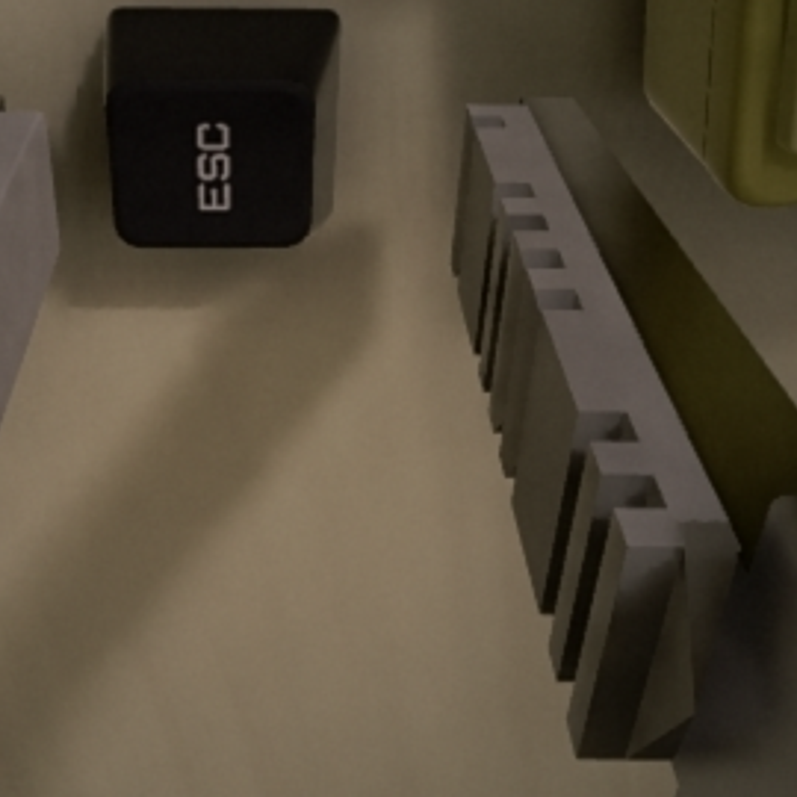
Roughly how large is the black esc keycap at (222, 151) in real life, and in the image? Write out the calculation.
Actual span ≈ 1.8 cm
Edges: (222, 6), (222, 247)
Apparent span = 247 − 6 = 241 px
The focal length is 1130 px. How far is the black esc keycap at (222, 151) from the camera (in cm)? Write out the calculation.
Distance from the camera = focal length × actual span / apparent span = 1130 × 1.8 / 241 = 8.4 cm
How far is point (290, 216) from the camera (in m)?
0.087
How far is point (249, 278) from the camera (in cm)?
10.1
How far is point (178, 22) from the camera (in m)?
0.085
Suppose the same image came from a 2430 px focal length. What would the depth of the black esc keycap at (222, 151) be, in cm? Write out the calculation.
Distance from the camera = focal length × actual span / apparent span = 2430 × 1.8 / 241 = 18.1 cm
